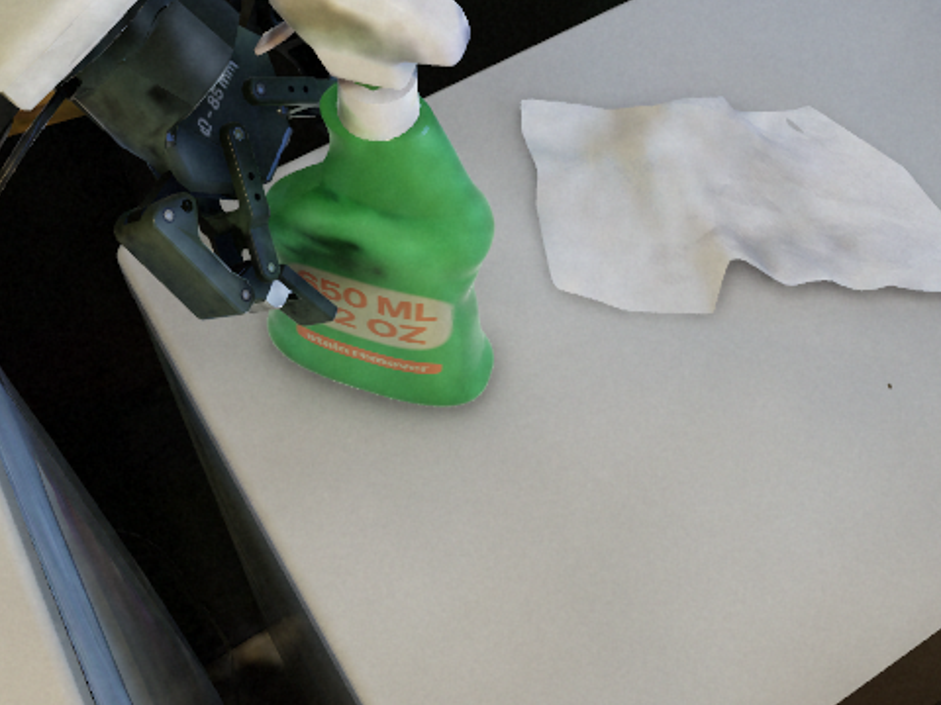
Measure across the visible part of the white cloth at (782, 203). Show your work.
Actual size ≈ 22.5 cm
Edge pixels: (537, 208), (931, 200)
Size in pixels = √((931 - 537)² + (208 - 200)²) = 394 px
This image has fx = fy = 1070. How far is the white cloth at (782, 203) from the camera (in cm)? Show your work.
Distance from the camera = focal length · actual size / size in pixels = 1070 · 22.5 / 394 = 61.1 cm
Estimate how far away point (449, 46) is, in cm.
36.3
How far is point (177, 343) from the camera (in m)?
0.58
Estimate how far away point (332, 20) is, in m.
0.37
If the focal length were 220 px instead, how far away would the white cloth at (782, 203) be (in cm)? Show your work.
Distance from the camera = focal length · actual size / size in pixels = 220 · 22.5 / 394 = 12.6 cm
